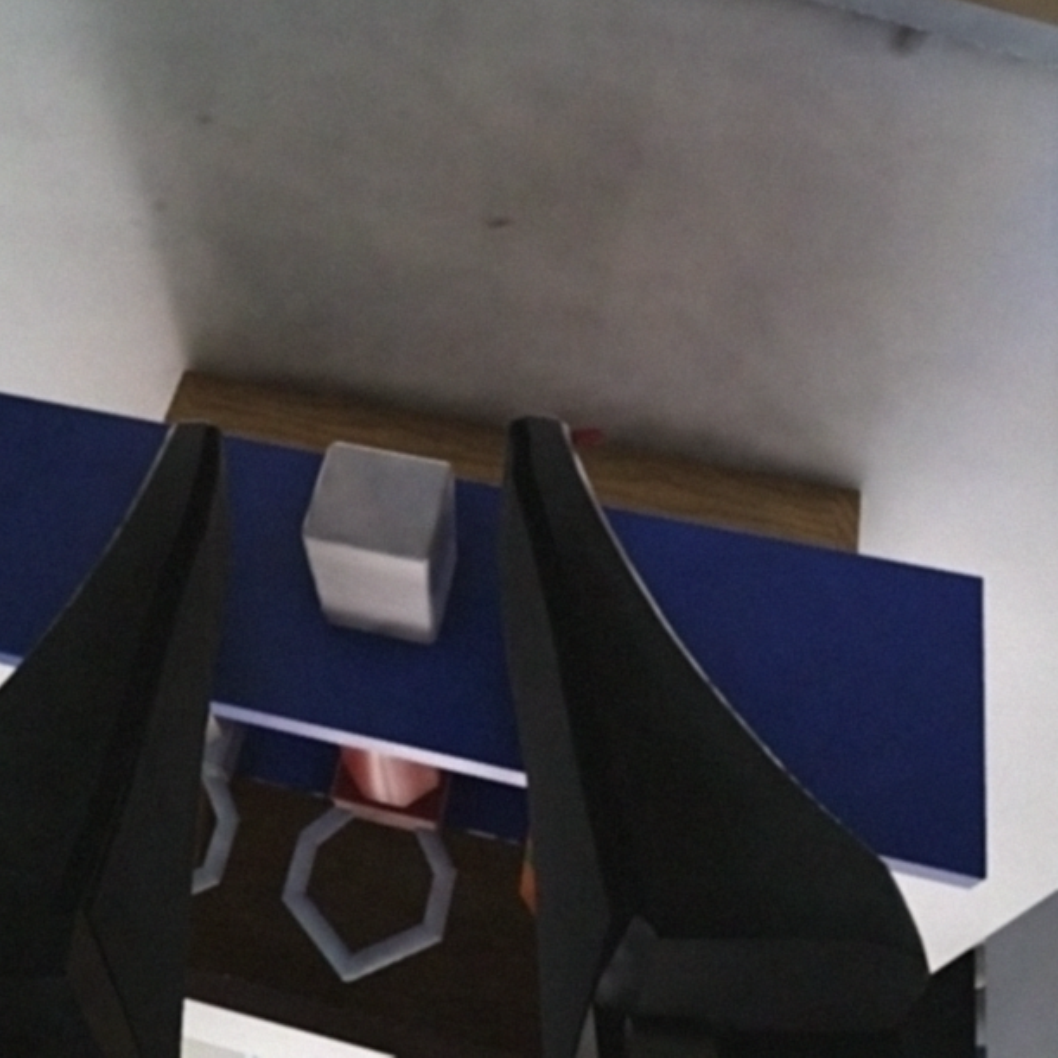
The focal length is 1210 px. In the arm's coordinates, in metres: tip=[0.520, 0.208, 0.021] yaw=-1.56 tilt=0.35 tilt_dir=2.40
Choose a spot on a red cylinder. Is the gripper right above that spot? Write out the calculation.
Red cylinder: at (376, 773)
Spot straight below the gripper: (377, 453)
Gap right in the picture ≈ 0.002 m
Gap up in the picture ≈ -0.093 m
Picture right, in the arm's axes = (cos(yaw), sin(yaw)) = (cos(-1.56), sin(-1.56)) = (0.011, -1.000)
Picture up, in the arm's axes = (-sin(yaw), cos(yaw)) = (1.000, 0.011)
Move = gap right * picture right + gap up * picture up = 0.002 * (0.011, -1.000) + (-0.093) * (1.000, 0.011) = (-0.093, -0.003) m
Target = tip + move = (0.520, 0.208) + (-0.093, -0.003) = (0.427, 0.205) m
Distance to move = sqrt((-0.093)^2 + (-0.003)^2) = 0.093 m
Lined up (within 0.02 m)? 0.093 >= 0.02, so no
